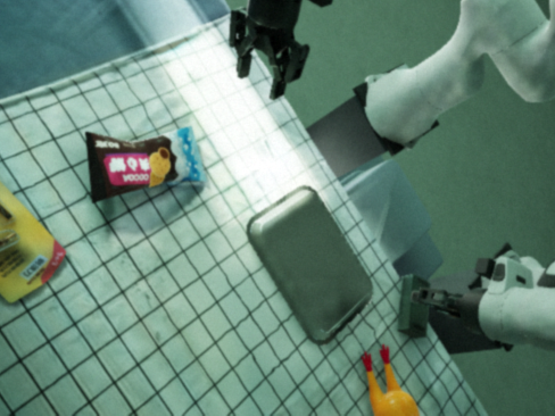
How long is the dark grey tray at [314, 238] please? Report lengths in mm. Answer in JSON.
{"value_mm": 255}
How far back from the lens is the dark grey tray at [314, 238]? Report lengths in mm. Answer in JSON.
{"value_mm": 1001}
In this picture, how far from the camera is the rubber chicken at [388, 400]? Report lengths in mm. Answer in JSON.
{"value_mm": 953}
